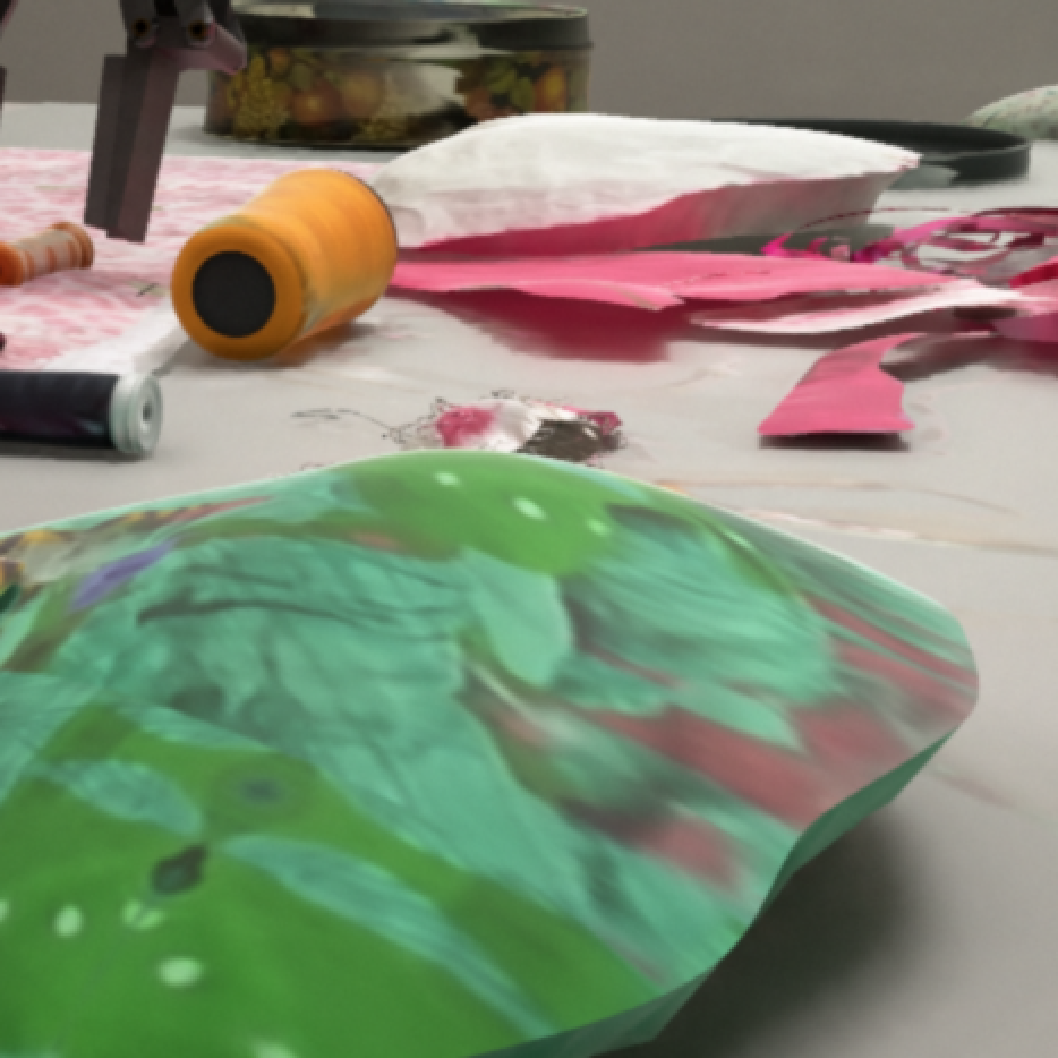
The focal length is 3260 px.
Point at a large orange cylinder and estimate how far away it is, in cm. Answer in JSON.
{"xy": [334, 268], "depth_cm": 95.5}
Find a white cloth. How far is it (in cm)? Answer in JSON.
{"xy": [667, 200], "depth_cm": 113.9}
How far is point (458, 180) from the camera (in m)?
1.154
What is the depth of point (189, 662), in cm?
47.0
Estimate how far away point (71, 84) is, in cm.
222.0
